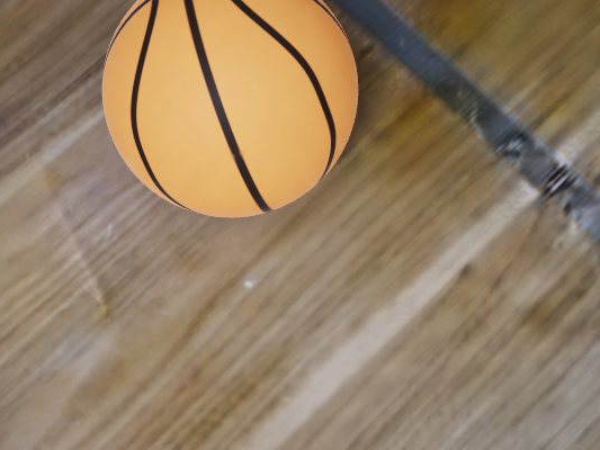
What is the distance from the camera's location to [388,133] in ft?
2.708

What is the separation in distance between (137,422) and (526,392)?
0.593 ft

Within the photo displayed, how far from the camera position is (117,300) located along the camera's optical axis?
0.792m

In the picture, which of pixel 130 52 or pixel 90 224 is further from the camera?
pixel 90 224

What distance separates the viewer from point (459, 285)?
802mm

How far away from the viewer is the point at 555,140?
0.828 m

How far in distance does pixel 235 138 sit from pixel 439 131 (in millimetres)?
148

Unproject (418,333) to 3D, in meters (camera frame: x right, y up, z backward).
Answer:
(0.056, -0.051, -0.793)

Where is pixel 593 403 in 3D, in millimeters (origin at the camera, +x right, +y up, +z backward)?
(137, -83, -786)

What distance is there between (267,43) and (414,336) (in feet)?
0.545

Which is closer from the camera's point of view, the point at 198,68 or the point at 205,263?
the point at 198,68

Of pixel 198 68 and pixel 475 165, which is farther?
pixel 475 165

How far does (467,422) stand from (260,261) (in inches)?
4.86

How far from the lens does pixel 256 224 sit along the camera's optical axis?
80.7 centimetres

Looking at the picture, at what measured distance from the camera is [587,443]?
780 millimetres

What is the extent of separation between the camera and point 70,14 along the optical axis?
839 mm

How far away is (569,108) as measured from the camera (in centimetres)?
83.4
